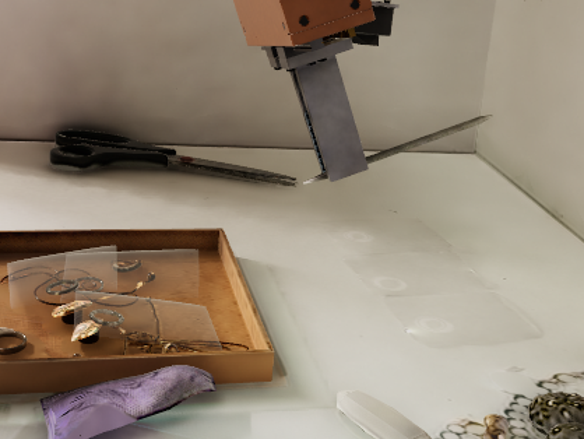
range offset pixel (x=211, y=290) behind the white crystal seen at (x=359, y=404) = 5 inches
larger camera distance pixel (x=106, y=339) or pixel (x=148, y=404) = pixel (x=106, y=339)
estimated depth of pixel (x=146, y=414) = 16 inches
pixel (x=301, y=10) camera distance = 17 inches
